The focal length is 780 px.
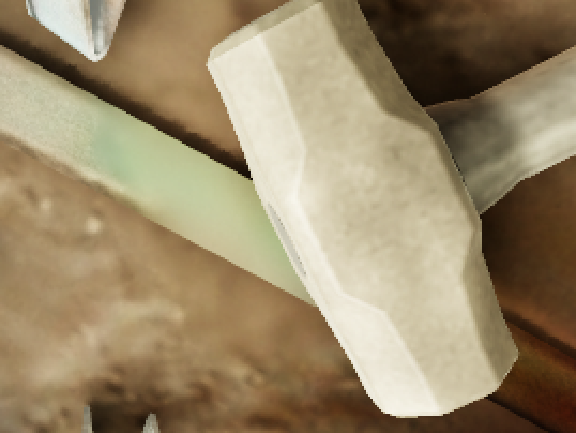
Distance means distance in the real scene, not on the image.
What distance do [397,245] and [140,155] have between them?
83 mm

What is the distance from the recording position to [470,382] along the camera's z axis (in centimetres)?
22.8

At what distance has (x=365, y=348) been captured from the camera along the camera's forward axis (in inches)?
9.02

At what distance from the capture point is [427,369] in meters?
0.225

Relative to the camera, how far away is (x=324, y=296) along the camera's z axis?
8.65 inches

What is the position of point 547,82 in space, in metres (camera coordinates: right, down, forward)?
(0.065, -0.035, 0.233)

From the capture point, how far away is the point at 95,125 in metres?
0.242

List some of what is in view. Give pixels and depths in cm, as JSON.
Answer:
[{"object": "flat steel strip", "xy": [544, 395], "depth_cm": 28.0}, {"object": "hammer", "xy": [362, 234], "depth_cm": 21.5}]

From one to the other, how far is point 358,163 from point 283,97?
0.026 metres

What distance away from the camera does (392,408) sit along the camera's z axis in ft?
0.770

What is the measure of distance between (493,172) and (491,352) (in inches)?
1.90

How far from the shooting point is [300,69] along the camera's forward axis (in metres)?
0.209

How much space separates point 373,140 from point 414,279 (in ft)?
0.126

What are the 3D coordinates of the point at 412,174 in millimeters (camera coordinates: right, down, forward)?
(30, -10, 216)

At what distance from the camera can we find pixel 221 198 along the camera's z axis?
0.828 ft
